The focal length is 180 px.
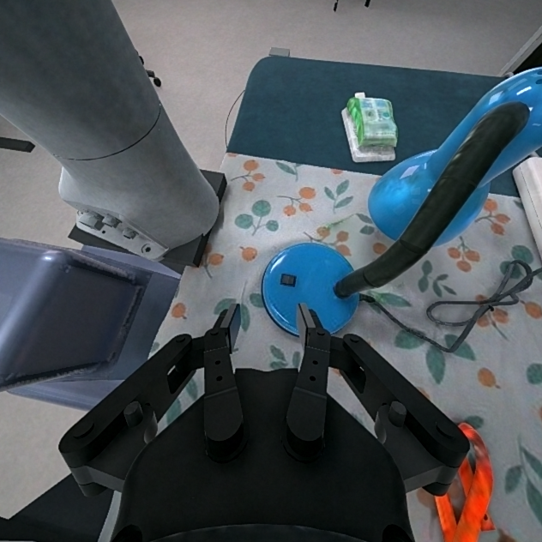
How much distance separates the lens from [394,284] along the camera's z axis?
0.923ft

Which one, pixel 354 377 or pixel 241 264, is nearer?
pixel 354 377

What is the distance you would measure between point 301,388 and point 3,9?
0.708 ft

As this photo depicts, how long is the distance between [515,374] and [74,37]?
54.3 cm

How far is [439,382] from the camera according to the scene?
0.792 feet

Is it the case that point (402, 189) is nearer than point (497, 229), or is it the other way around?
point (402, 189)

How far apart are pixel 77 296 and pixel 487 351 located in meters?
0.63

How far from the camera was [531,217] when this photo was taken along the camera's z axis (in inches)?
12.16

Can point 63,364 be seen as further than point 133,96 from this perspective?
Yes

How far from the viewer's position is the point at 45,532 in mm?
196

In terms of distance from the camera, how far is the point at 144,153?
0.534ft

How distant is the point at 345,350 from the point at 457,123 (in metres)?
0.59

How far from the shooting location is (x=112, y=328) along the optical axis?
1.217 ft

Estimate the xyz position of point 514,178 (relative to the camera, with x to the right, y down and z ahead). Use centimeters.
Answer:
(46.7, -17.8, 34.5)

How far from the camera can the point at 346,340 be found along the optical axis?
104mm

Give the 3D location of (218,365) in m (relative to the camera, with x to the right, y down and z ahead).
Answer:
(-0.024, 0.043, 0.081)

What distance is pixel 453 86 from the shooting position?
1.396ft

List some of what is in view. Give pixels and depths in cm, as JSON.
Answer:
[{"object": "green tissue pack", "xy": [376, 112], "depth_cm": 35.0}, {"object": "orange lanyard", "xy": [452, 533], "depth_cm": 19.4}, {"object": "black power cord", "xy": [523, 285], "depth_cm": 25.5}, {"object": "blue desk lamp", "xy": [328, 282], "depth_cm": 25.3}]
